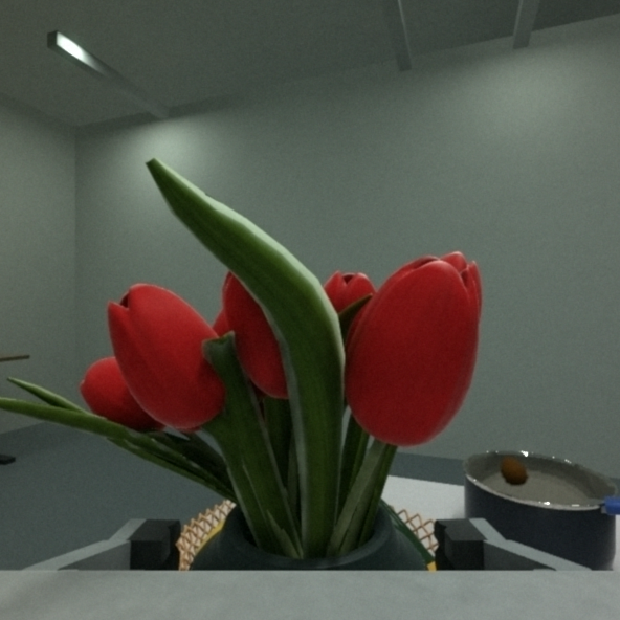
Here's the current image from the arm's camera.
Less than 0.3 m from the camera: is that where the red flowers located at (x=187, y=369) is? yes
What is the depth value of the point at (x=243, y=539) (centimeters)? 14.4 cm
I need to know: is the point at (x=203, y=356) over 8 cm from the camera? yes
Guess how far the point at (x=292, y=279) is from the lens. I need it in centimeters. 9.9 cm
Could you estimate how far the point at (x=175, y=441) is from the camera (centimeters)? 18.1 cm
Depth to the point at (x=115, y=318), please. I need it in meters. 0.123 m
